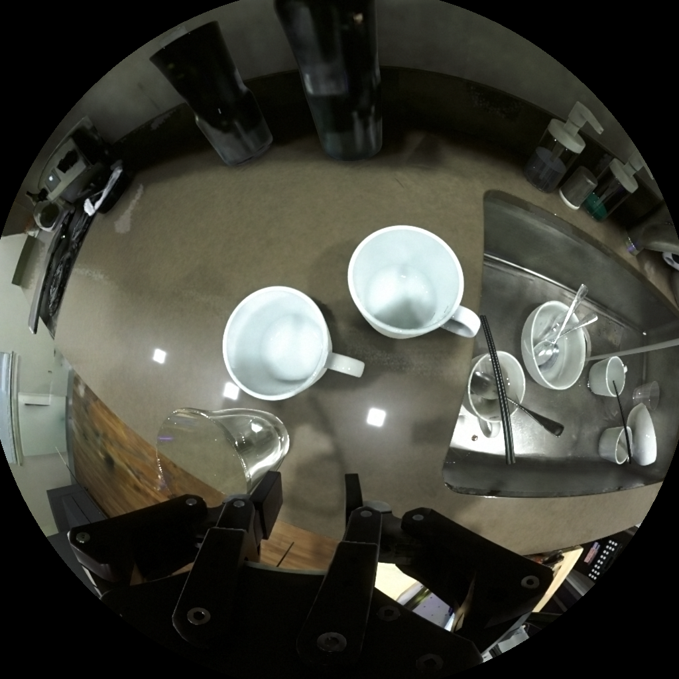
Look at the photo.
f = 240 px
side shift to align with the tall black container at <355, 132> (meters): right: 0.03
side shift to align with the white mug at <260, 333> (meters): left: 0.06
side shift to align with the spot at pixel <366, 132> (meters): right: 0.05
